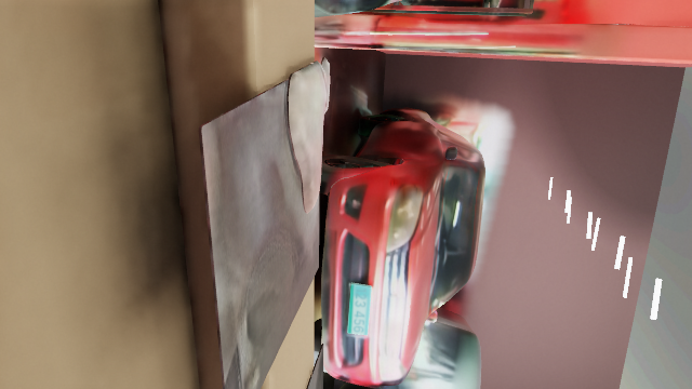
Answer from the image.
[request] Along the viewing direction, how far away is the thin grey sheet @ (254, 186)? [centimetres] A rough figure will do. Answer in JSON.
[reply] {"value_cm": 16}
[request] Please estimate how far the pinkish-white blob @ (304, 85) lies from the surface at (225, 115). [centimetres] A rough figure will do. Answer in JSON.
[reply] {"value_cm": 7}
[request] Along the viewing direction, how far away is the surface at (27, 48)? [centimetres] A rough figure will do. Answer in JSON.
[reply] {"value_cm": 11}
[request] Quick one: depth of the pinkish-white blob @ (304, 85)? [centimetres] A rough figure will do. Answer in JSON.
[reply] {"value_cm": 19}
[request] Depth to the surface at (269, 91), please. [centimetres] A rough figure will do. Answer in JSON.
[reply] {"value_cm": 16}
